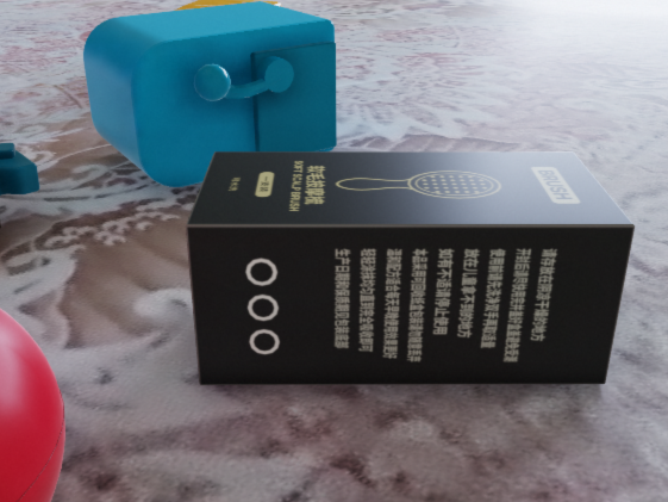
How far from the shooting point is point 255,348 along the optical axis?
0.151m

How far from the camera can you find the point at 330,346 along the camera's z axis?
0.495 feet

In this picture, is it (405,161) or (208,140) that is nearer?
(405,161)

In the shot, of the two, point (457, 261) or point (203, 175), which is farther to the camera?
point (203, 175)

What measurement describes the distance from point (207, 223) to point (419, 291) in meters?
0.043

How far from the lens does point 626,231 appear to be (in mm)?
139

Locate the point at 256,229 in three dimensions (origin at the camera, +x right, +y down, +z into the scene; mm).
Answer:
(-14, -4, 138)

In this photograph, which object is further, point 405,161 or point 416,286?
point 405,161

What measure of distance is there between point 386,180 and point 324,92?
10.9 centimetres

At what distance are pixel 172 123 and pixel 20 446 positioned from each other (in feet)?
0.499

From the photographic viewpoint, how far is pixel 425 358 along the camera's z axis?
0.152 metres

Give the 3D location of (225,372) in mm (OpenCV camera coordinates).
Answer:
(-22, 24, 154)

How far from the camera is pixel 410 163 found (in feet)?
0.540

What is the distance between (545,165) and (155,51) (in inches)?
4.81

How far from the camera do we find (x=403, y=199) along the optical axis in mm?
148

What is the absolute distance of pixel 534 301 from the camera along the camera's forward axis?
14.6 cm

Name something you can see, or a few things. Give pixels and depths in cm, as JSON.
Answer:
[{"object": "blue pencil sharpener", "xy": [274, 55], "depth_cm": 23.9}, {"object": "black carton", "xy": [331, 235], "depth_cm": 13.9}]

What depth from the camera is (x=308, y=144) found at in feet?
0.858
